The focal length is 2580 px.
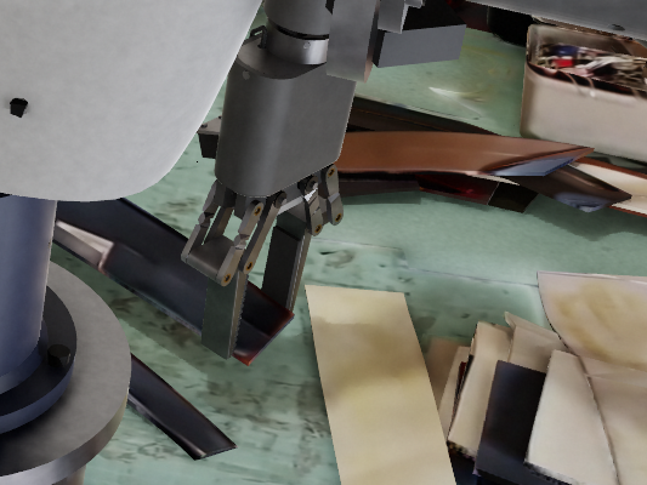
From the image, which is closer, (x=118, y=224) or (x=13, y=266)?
(x=13, y=266)

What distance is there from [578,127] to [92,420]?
0.77 m

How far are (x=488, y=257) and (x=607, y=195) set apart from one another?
0.330 ft

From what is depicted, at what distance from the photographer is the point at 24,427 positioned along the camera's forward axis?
1.13m

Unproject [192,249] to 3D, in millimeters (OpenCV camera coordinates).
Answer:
(-75, 4, 1482)

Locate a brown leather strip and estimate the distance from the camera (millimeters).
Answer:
[454,152], 1772 millimeters

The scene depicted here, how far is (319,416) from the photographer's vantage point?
5.078 ft

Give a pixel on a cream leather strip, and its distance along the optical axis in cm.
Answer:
[398,403], 154.7 cm

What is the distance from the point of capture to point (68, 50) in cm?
95.7

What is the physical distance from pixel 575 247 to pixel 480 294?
99 mm

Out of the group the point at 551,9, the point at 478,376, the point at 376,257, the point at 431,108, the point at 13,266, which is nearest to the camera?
the point at 551,9

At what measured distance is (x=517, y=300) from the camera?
1.68 meters

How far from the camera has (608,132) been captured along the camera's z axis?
183.3 centimetres

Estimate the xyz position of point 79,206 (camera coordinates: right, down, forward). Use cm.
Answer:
(-15.3, -2.2, 161.4)

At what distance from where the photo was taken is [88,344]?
1.18 meters

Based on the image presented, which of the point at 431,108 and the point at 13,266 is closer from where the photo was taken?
the point at 13,266

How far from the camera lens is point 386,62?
1012 mm

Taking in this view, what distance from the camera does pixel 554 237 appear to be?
1.75 metres

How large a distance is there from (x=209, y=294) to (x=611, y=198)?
0.36 metres
